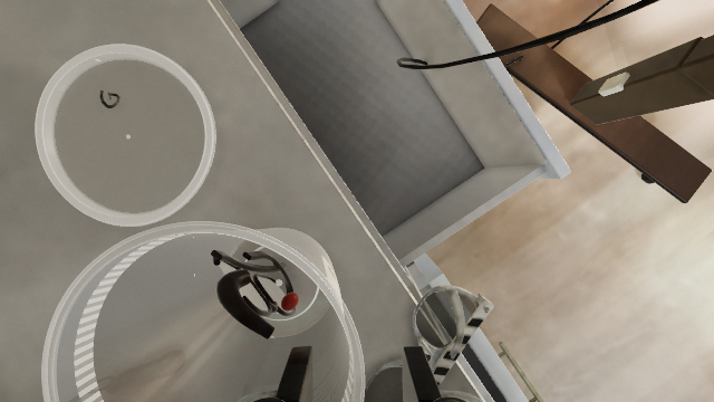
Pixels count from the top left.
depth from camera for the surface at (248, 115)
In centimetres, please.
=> About 27.2cm.
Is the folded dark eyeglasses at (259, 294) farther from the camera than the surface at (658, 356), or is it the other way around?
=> It would be the surface at (658, 356).
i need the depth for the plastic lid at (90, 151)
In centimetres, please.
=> About 27.2cm.
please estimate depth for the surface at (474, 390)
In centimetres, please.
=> The surface at (474, 390) sits about 28.9cm away.
